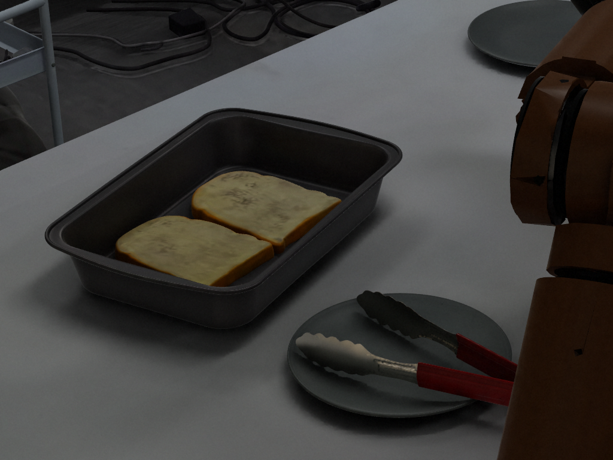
- straight-line distance the dark grey baking tray at pixel (230, 136) to the surface at (454, 3): 0.53 m
- true distance the surface at (148, 281) to the surface at (330, 129): 0.35 m
- larger camera distance the dark grey baking tray at pixel (230, 136) or the surface at (148, 281): The dark grey baking tray at pixel (230, 136)
- the surface at (454, 3) distance from viewpoint: 2.47 m
- depth of the surface at (330, 129): 2.03 m
- camera depth of the surface at (575, 421): 1.13 m
